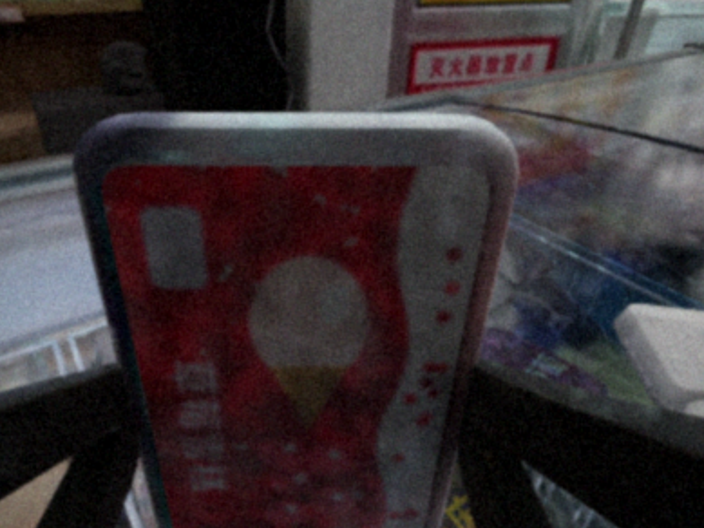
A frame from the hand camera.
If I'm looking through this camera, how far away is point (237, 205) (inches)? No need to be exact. 3 inches
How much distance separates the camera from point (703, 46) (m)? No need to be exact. 1.12 metres
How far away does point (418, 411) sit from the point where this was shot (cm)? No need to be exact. 9 centimetres
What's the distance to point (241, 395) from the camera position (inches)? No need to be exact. 3 inches
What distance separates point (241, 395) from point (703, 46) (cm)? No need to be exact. 138 centimetres
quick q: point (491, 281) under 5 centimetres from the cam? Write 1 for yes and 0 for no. 0
